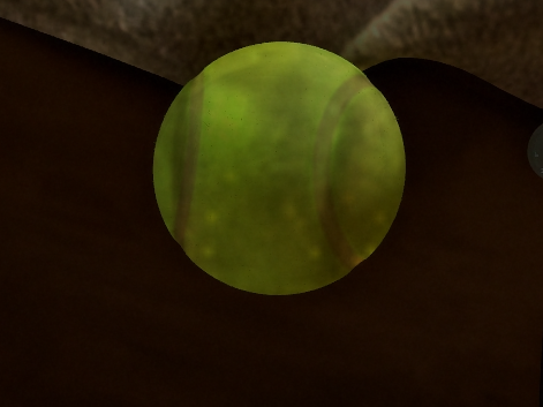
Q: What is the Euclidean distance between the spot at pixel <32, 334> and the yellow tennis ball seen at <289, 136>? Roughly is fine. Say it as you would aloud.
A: Eleven centimetres
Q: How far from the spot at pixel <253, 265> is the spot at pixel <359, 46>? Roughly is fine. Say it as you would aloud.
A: Seven centimetres
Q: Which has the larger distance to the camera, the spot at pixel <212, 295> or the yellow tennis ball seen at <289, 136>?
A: The spot at pixel <212, 295>
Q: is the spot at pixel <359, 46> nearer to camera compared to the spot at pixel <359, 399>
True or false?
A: True
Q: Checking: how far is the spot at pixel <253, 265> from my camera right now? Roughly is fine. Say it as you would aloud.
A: Eighteen centimetres
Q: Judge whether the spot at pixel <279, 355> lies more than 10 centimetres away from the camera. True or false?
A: True
